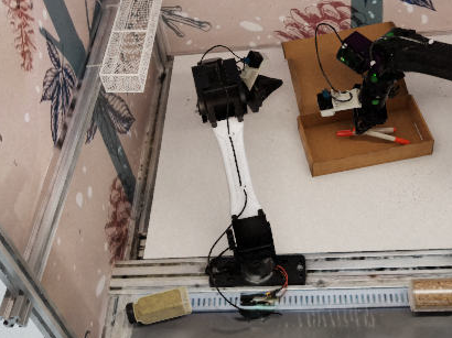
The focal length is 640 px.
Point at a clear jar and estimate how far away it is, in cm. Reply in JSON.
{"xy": [168, 298], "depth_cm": 127.7}
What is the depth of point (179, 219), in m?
1.470
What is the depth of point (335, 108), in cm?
139.0
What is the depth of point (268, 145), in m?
1.578
